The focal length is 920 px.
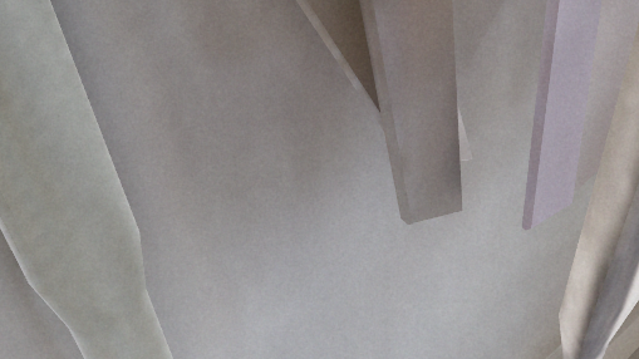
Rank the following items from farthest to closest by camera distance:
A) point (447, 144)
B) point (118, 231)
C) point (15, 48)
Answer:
point (447, 144), point (118, 231), point (15, 48)

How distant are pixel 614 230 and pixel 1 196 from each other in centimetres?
7.5

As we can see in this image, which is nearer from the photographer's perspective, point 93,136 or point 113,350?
point 93,136

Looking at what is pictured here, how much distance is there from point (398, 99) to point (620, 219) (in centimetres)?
4.4

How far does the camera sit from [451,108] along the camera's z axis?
5.88 inches

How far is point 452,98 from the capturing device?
0.485ft

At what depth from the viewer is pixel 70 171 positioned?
118 millimetres

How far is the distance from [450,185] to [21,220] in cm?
7.6

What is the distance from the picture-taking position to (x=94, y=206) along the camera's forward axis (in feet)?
0.41

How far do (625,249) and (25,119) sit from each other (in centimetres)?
7.4

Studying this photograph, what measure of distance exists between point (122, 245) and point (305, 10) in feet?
0.14

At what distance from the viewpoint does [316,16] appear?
5.00 inches

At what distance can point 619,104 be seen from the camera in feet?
0.31

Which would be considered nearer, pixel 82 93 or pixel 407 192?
pixel 82 93

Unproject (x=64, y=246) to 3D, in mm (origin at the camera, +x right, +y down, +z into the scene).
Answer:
(-34, 9, 124)

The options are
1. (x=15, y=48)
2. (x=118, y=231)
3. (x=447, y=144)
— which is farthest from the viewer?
(x=447, y=144)

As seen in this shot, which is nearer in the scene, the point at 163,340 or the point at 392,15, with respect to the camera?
the point at 392,15

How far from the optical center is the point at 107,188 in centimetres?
12.5

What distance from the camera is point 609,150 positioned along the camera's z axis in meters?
0.10

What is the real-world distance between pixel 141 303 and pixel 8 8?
0.182 feet

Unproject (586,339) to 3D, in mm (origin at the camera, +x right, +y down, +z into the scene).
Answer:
(38, 23, 127)

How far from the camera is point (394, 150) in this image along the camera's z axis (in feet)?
0.48

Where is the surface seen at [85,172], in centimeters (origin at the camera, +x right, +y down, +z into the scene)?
(-3.0, -0.1, 12.0)
